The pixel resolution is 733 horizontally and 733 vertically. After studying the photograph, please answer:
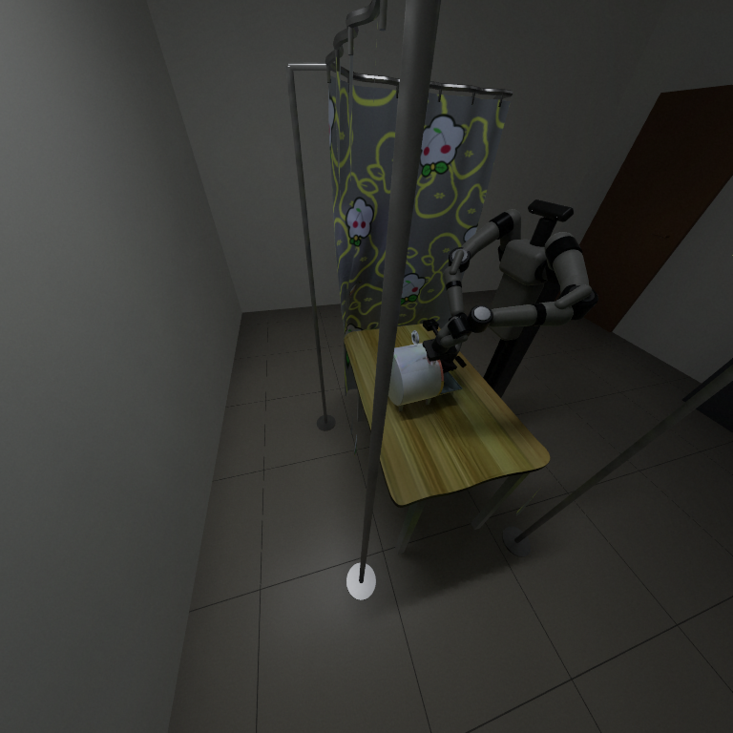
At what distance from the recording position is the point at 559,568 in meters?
1.317

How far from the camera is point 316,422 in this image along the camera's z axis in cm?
194.3

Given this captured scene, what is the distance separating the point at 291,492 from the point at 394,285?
62.81 inches

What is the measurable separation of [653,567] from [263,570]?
1.969 meters

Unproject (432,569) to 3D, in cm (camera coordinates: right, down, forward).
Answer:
(33.0, 100.8, 129.5)

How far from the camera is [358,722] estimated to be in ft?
3.100

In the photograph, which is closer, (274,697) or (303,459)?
(274,697)

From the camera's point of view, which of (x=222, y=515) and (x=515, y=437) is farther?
(x=222, y=515)

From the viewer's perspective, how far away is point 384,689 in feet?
3.296

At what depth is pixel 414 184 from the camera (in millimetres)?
222

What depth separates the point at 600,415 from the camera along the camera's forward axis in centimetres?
209.5

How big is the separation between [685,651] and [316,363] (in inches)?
102.12

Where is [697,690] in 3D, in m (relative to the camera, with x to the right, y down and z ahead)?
(1.309, 1.282, 1.032)

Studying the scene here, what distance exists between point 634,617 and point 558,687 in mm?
504

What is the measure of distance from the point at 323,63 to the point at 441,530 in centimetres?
197.9

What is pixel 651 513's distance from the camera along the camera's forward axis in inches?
60.40

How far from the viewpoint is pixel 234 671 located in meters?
1.025

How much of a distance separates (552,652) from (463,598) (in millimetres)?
369

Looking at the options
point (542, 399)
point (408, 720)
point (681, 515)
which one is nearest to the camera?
point (408, 720)

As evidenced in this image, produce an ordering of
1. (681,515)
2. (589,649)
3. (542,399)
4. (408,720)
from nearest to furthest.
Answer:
(408,720) → (589,649) → (681,515) → (542,399)

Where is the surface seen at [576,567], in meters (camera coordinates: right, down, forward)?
(1.068, 1.020, 1.323)

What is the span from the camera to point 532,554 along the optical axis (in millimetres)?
1357

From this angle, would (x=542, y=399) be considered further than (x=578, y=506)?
Yes
